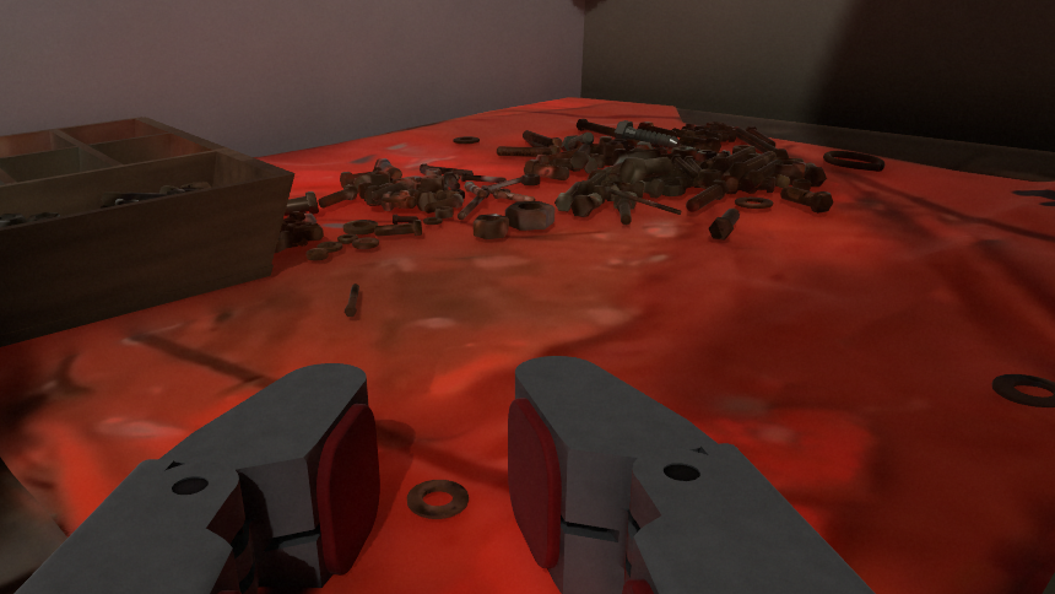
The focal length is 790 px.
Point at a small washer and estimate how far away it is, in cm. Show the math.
Position in the image: (434, 512)
Edges: (407, 499), (468, 499)
Size in the image = 468 − 407 = 61 px
Real size ≈ 1.5 cm
Distance from the camera = focal length × real size / size in the image = 790 × 1.5 / 61 = 19.4 cm
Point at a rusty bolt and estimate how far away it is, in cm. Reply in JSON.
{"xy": [627, 169], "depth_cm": 42.8}
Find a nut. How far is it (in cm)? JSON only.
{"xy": [534, 215], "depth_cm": 38.4}
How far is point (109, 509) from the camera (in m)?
0.13
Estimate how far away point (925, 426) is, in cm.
21.8
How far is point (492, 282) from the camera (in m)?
0.33
